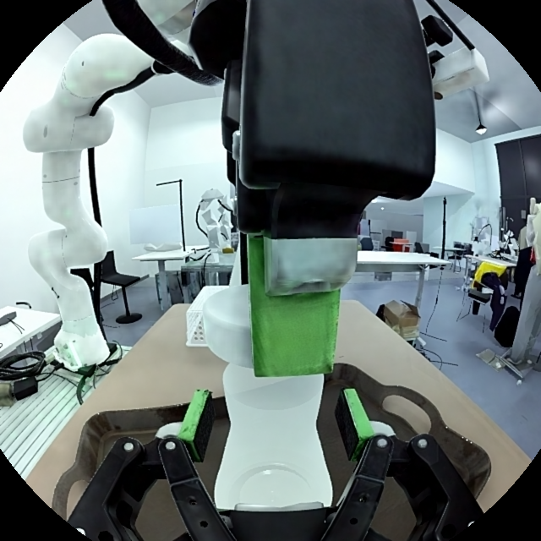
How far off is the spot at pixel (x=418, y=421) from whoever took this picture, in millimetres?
203 millimetres
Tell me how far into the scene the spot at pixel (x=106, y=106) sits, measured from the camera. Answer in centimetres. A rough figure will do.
29 centimetres
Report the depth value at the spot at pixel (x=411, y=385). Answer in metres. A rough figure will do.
0.28 metres
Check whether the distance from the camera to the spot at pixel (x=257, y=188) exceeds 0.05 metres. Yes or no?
no
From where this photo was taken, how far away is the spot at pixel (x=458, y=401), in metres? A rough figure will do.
0.21 metres
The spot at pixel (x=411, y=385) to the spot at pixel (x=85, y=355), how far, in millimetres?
766 millimetres
